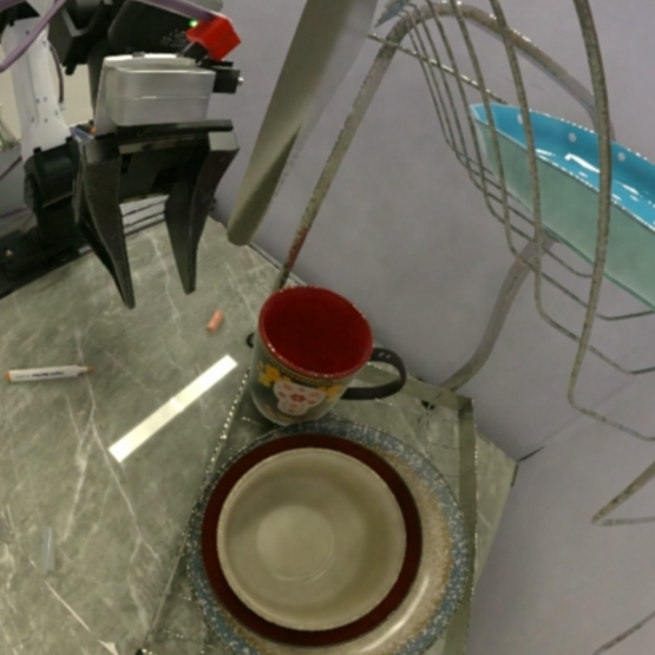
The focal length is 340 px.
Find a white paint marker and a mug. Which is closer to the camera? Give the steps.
White paint marker: pixel (76, 371), depth: about 31.5 cm
Mug: pixel (303, 323), depth: about 36.7 cm
Depths: 31.5 < 36.7
Closer to the camera: white paint marker
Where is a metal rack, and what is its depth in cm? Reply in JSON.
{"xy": [466, 405], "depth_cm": 40.9}
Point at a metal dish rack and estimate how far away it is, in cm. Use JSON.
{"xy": [254, 185], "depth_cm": 2.0}
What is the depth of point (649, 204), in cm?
13.1
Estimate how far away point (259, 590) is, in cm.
21.0
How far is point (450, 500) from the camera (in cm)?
29.0
